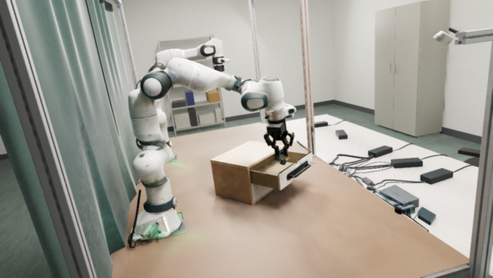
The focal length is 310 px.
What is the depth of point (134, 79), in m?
2.768
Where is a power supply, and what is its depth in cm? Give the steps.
Position in the image: (442, 173)
Endpoints: (421, 180), (452, 171)
Size in pixels = sqrt((452 - 421)**2 + (180 - 171)**2) = 32 px
Physical size ~ 17.1 cm
Depth = focal length * physical size / size in pixels = 310 * 17.1 / 32 = 165.7 cm
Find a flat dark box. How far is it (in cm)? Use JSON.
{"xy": [428, 216], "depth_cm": 132.1}
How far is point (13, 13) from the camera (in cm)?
58.3
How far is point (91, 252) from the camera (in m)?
0.985
